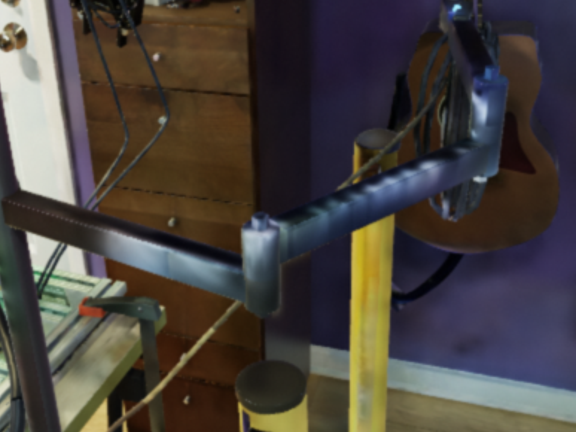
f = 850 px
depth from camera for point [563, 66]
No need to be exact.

Approximately 1.8 m.

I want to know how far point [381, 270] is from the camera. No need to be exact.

About 1.3 m from the camera.

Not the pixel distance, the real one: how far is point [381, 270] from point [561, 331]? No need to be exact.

~1.0 m

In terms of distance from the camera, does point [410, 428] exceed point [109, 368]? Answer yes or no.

Yes.

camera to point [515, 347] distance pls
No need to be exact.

2.2 m from the camera.

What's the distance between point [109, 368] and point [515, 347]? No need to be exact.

It comes to 1.3 m.

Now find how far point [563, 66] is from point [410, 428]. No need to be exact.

About 1.0 m, straight-line.

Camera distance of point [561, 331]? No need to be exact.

It's roughly 2.1 m from the lens.

